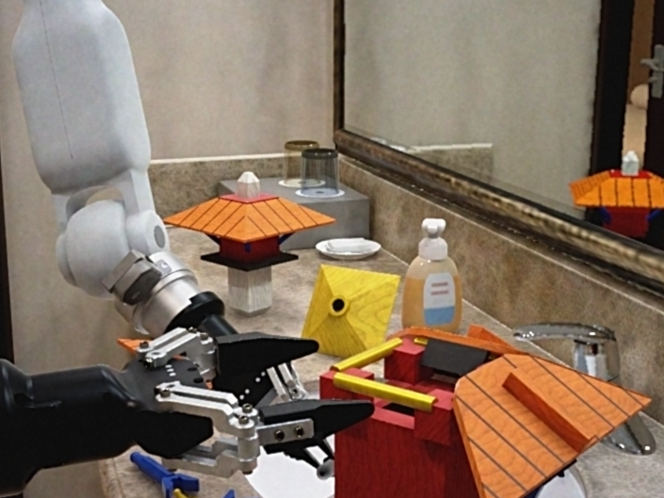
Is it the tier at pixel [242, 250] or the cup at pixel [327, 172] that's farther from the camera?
The cup

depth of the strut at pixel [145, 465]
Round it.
4 feet

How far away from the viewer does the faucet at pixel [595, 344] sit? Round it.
4 feet

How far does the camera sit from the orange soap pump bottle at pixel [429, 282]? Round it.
5 feet

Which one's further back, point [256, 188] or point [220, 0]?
Point [220, 0]

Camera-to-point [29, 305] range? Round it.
7 feet

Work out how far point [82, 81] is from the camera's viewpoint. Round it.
3 feet

